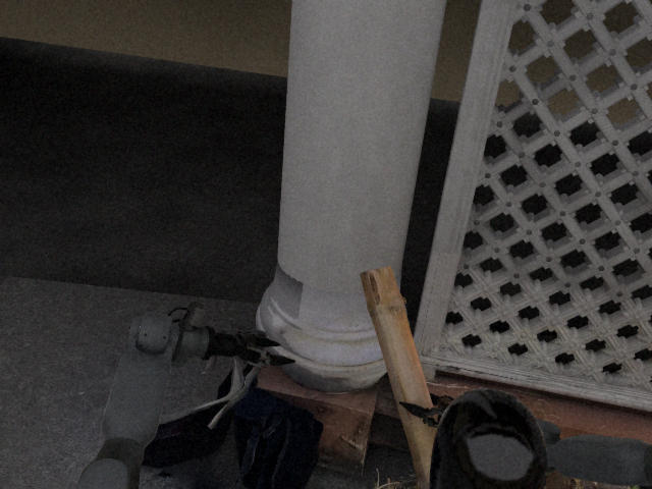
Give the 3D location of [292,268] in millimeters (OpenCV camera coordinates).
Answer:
(-93, 67, 1825)

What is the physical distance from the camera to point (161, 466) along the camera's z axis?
205.1 cm

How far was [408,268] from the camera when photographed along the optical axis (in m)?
3.199

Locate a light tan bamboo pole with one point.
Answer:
(384,288)

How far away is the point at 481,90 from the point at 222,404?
1099mm

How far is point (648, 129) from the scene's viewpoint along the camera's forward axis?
1.565 metres

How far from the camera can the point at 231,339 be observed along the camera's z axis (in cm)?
137.3

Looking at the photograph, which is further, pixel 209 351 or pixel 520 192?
pixel 520 192

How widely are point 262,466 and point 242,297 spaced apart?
1123mm

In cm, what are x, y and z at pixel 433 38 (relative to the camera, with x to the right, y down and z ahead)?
(25.0, -47.9, 151.7)

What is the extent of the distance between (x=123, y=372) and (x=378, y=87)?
2.719 feet

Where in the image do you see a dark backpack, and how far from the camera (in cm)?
(289, 434), 178.7 cm

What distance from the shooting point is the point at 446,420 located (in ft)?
2.660

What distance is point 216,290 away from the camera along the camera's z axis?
2.908 meters

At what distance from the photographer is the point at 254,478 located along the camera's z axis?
6.522 feet

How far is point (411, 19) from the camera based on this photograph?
56.64 inches

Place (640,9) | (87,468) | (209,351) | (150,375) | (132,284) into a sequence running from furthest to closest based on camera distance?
(132,284) > (640,9) > (209,351) > (150,375) > (87,468)

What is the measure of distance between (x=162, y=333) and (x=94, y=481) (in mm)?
325

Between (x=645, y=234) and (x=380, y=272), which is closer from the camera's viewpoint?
(x=380, y=272)
